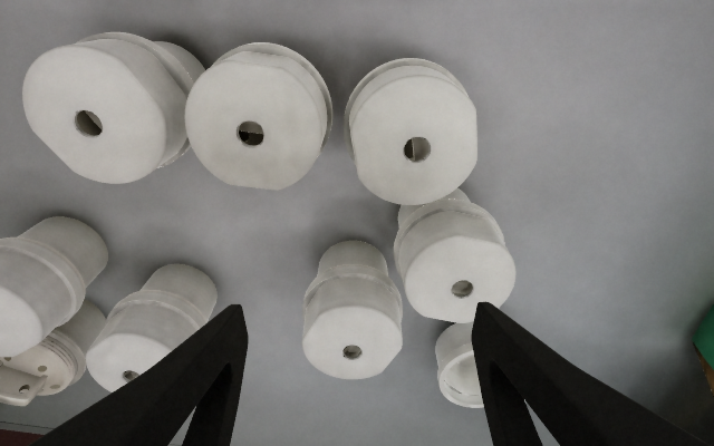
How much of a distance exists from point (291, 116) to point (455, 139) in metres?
0.054

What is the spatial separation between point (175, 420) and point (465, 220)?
12.9 centimetres

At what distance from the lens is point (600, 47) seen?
177 millimetres

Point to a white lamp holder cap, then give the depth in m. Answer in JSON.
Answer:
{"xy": [471, 248], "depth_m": 0.154}

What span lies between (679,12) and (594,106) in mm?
47

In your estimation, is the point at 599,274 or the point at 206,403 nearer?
the point at 206,403

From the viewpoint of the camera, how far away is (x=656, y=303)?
0.810 ft

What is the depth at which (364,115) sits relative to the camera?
0.130 meters

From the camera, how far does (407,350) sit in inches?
10.45

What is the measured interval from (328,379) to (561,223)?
0.598 feet

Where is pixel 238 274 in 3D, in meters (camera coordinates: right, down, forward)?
(-0.071, 0.031, 0.235)

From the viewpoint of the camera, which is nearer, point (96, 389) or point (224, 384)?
point (224, 384)

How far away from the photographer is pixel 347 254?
0.688 feet

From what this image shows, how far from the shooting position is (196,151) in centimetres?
13.6

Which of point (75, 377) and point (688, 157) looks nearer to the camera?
point (688, 157)

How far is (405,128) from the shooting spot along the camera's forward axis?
0.423ft

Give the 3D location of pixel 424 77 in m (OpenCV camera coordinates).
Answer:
(0.021, -0.046, 0.125)

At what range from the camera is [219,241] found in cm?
22.4
